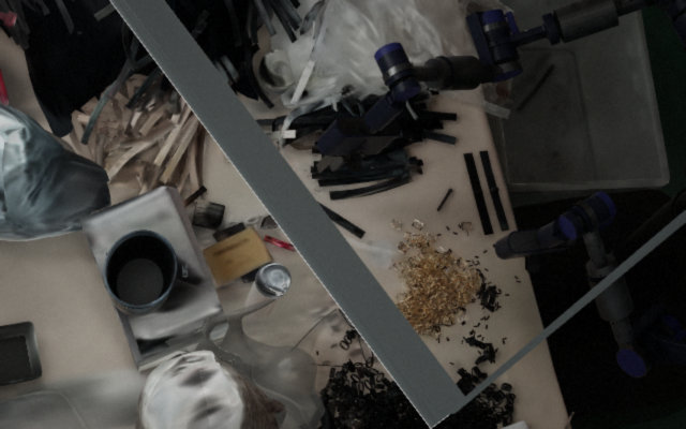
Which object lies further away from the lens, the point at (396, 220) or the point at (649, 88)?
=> point at (649, 88)
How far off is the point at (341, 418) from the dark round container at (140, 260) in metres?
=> 0.54
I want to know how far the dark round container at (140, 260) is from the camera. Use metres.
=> 2.71
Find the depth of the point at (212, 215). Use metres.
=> 2.90
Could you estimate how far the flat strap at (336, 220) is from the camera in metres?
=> 2.97
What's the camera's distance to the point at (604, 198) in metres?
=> 2.65
